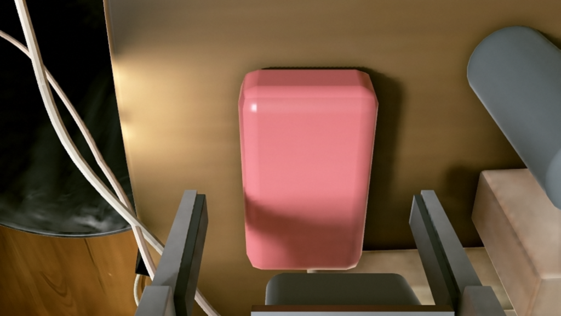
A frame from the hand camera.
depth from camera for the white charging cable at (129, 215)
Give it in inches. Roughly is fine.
Estimated at 8 in.

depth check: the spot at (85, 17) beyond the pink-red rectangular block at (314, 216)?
yes

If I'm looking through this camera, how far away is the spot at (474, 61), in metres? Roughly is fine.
About 0.17 m.

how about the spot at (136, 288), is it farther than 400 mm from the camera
yes

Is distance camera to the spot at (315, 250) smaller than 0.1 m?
no

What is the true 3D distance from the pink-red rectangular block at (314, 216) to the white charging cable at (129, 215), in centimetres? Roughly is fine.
Looks like 8 cm.

